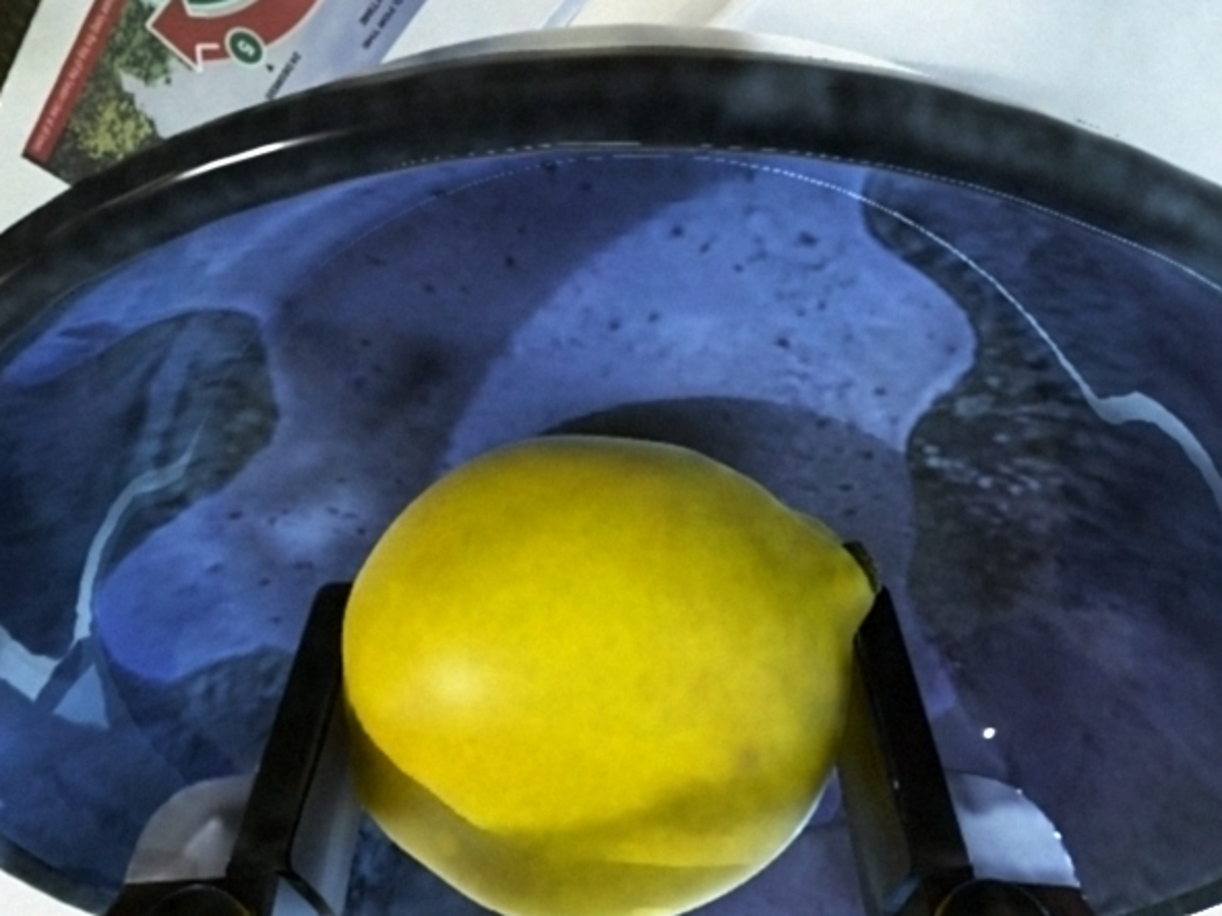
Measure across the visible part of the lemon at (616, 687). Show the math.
Physical span ≈ 6.2 cm
Endpoints: (345, 618), (839, 744)
Span in the image = sqrt((839 - 345)^2 + (744 - 618)^2) = 510 px
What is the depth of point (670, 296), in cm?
11.0
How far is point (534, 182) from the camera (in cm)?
9.4
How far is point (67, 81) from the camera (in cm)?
26.3
